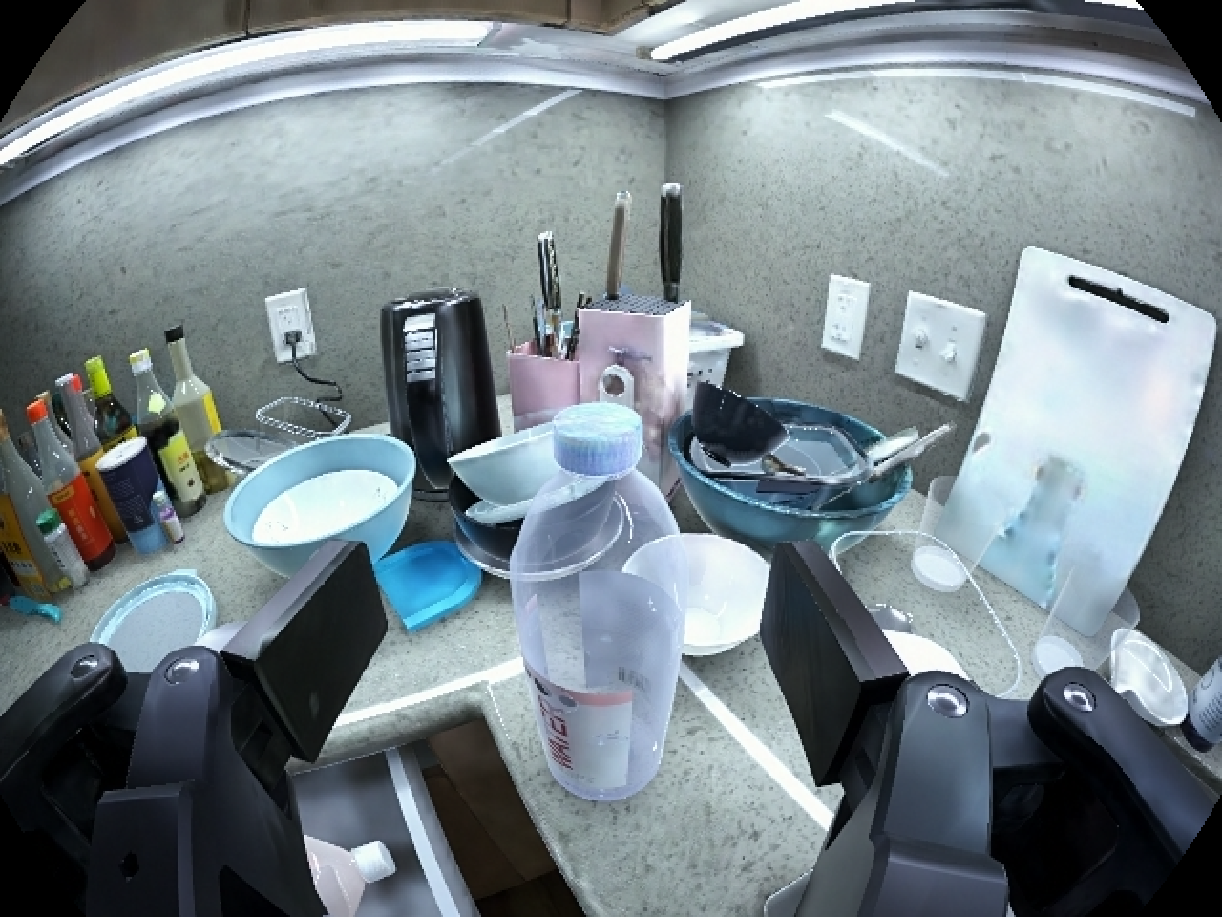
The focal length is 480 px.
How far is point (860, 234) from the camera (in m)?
0.56
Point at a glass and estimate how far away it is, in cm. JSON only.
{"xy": [1106, 610], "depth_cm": 26.9}
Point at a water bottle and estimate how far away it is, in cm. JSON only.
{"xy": [583, 644], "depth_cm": 17.7}
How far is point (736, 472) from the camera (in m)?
0.44
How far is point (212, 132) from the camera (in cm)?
42.3
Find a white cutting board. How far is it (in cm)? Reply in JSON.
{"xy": [1102, 384], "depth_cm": 30.4}
